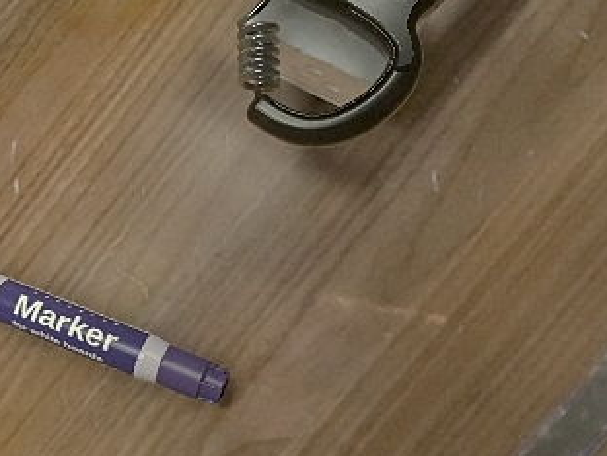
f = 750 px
Question: Report the point-to-point distance between point 115,28 and point 539,55. Use centimeters.
Answer: My estimate is 18.1 cm.

Question: Range to point 127,133? Use centimeters.
Answer: About 32.8 cm.

Question: What's the spatial distance between point 549,248 and point 257,137? Use centimeters.
Answer: I'd say 12.7 cm.

